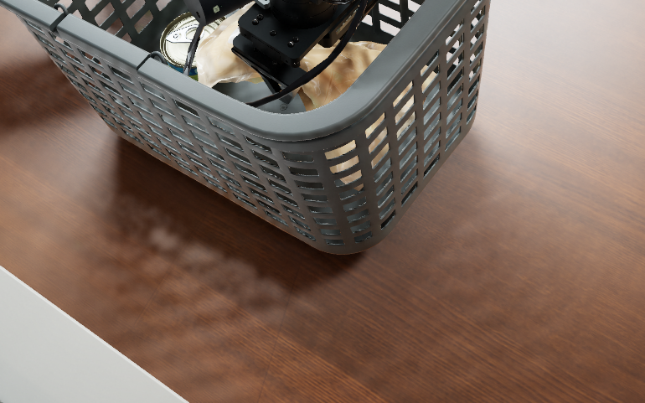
**Question:** The grey plastic basket near (163, 117) vs the spot at (539, 387), which is nearer the lens?
**Answer:** Of the grey plastic basket near (163, 117) and the spot at (539, 387), the camera is closer to the spot at (539, 387).

**Question:** The spot at (229, 276) — depth?
**Answer:** In this image, the depth of the spot at (229, 276) is roughly 101 cm.

**Question:** I want to know how far the spot at (356, 185) is from the camera.
**Answer:** The spot at (356, 185) appears at a camera distance of 85 cm.

**Question:** What's the z-distance of the spot at (340, 116) from the camera?
**Answer:** Relative to the camera, the spot at (340, 116) sits at a depth of 73 cm.

**Question:** Is the spot at (533, 287) further away from the camera than the spot at (73, 108)?
**Answer:** no

**Question:** Estimate the camera's range to the spot at (466, 275).
**Answer:** Looking through the camera, the spot at (466, 275) is about 97 cm away.

**Question:** Can you estimate how far the grey plastic basket near (163, 117) is from the spot at (73, 108)?
**Answer:** A string stretched from the spot at (73, 108) to the grey plastic basket near (163, 117) would measure 12 cm.

